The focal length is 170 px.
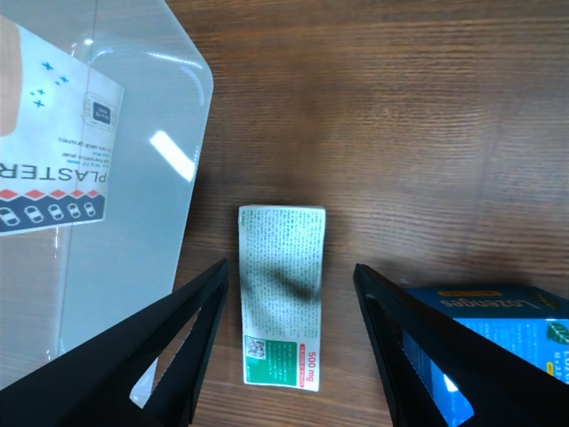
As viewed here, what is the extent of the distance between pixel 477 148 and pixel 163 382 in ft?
0.657

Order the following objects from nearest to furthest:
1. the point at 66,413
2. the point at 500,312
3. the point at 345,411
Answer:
the point at 66,413, the point at 500,312, the point at 345,411

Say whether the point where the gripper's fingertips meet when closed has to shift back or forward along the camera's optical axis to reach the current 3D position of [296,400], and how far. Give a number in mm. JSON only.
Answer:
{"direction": "forward", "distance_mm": 38}

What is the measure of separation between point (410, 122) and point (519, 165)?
0.069m

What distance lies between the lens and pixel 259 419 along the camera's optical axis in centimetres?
14.4

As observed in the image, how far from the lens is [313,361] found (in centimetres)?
10.4

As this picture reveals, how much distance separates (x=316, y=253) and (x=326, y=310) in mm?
60

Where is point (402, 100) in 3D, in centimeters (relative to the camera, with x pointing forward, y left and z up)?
(10.3, -7.3, 7.0)

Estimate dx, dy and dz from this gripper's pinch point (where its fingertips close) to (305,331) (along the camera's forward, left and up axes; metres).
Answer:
(0.001, -0.008, -0.039)

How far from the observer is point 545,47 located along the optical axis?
0.092 metres

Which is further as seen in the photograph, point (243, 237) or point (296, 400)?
point (296, 400)

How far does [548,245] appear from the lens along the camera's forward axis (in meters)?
0.103

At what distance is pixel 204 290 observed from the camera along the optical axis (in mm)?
69

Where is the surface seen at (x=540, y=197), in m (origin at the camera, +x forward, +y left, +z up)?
(0.100, -0.155, 0.010)

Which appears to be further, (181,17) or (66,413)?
(181,17)

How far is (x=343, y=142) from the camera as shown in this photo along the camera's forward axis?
11.0 cm

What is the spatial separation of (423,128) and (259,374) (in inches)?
7.45

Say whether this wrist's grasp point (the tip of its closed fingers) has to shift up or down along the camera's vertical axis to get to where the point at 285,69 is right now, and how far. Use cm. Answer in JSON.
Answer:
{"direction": "up", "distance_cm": 12.7}

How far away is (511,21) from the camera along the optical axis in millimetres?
92

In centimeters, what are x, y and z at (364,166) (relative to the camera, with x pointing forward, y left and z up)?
(11.0, -5.3, 3.1)

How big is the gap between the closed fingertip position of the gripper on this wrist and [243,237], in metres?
0.035

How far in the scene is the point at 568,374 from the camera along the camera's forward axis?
0.081m

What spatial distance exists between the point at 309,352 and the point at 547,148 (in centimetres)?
18.6

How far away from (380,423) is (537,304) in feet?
0.454

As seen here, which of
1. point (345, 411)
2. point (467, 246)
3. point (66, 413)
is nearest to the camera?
point (66, 413)

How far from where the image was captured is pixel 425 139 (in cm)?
10.4
